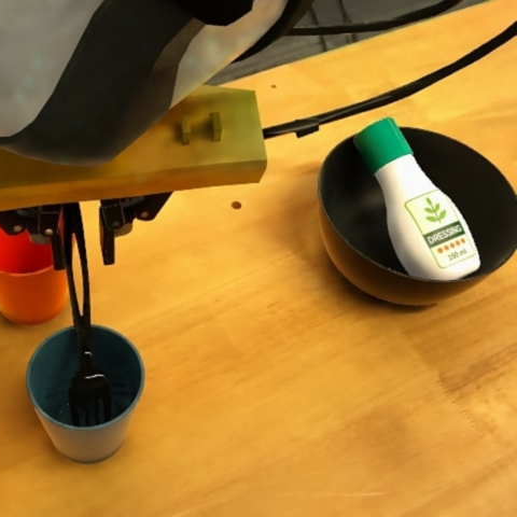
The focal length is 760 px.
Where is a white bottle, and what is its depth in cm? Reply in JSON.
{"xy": [414, 229], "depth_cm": 61.4}
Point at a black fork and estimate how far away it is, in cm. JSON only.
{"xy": [87, 389], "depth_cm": 50.9}
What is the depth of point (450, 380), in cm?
60.6
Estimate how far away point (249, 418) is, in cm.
57.5
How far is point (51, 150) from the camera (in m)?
0.20
